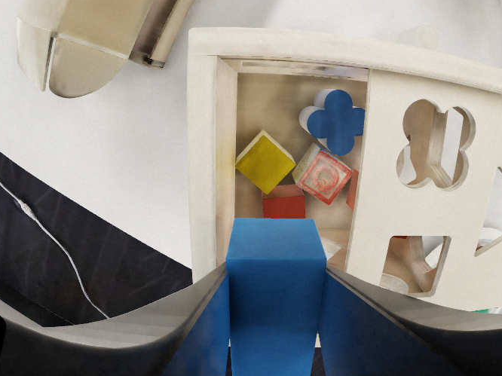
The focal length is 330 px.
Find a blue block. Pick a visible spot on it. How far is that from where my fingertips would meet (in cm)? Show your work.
Where the fingertips would meet: at (270, 270), depth ≈ 11.5 cm
Blue block: at (280, 354), depth ≈ 10.6 cm
Ahead = object depth − fingertip depth = 10.6 − 11.5 = -0.9 cm
Right of the fingertips ≈ 0.4 cm
Down from the fingertips ≈ 2.9 cm
Total distance = √(ahead² + right² + down²) = √((-0.9)² + 0.4² + 2.9²) = 3.1 cm
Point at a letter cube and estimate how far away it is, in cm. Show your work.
Position in the image: (315, 169)
Edge pixels: (308, 192), (334, 155)
Span in the image = √((334 − 308)² + (192 − 155)²) = 45 px
True span ≈ 3.2 cm
Depth = focal length × true span ÷ span in the image = 330 × 3.2 ÷ 45 = 23.5 cm
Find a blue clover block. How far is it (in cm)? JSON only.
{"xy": [330, 113], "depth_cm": 19.8}
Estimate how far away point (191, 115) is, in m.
0.113
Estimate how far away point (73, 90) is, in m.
0.152
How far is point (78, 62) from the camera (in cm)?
13.8
